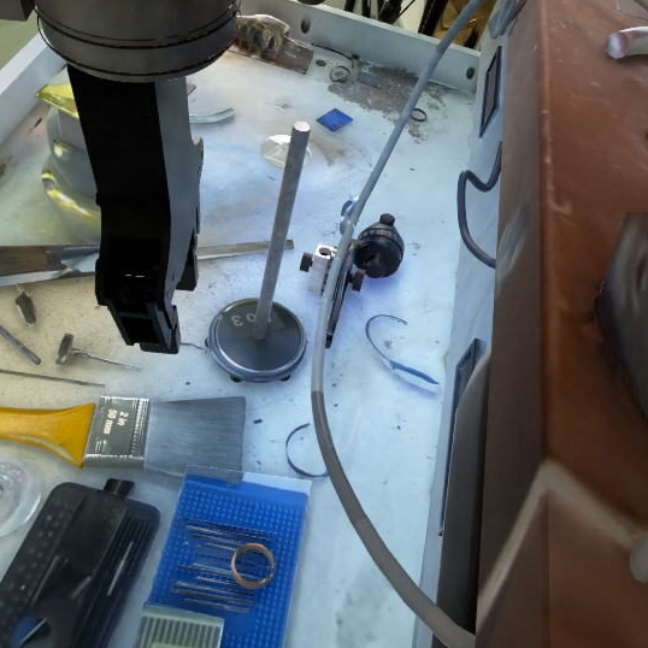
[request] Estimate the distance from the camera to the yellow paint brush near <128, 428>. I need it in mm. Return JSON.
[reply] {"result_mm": 398}
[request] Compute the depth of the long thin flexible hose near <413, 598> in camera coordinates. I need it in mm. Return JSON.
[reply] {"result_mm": 160}
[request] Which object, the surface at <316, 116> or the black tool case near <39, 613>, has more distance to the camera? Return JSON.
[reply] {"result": "surface at <316, 116>"}
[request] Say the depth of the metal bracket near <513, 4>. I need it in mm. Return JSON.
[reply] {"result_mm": 299}
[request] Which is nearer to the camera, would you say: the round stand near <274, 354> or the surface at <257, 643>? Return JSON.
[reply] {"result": "surface at <257, 643>"}
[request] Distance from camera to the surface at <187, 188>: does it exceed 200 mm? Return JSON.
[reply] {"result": true}
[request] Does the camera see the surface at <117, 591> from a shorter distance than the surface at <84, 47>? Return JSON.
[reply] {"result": false}
